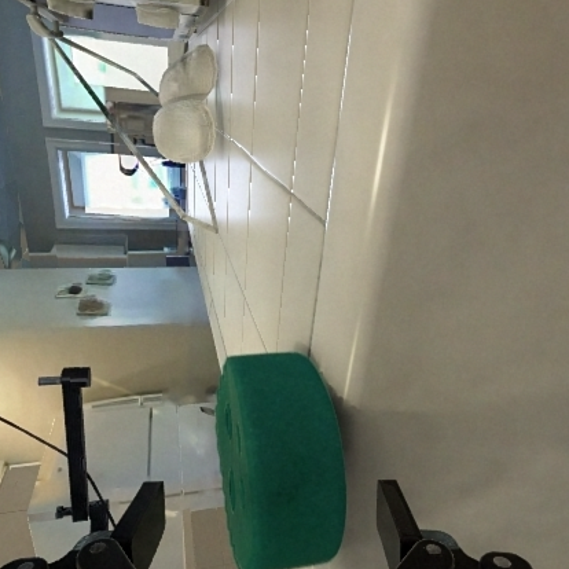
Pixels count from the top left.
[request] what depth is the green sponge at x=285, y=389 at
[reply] Roughly 187 mm from the viewpoint.
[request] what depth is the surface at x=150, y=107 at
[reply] Roughly 886 mm from the viewpoint.
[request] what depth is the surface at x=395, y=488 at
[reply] Roughly 169 mm from the viewpoint.
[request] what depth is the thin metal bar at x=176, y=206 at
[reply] Roughly 558 mm from the viewpoint.
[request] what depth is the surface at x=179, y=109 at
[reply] Roughly 466 mm from the viewpoint.
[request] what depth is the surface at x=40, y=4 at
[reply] Roughly 507 mm from the viewpoint.
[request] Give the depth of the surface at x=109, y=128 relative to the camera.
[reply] 880 mm or so.
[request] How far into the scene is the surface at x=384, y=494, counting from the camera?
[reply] The depth is 165 mm.
